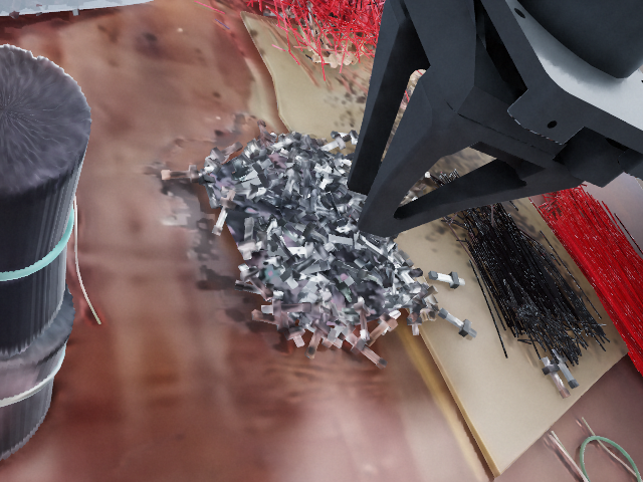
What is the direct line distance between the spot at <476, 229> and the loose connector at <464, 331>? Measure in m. 0.077
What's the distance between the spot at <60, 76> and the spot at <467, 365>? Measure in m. 0.220
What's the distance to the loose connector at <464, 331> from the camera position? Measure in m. 0.304
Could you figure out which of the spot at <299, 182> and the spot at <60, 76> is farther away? spot at <299, 182>
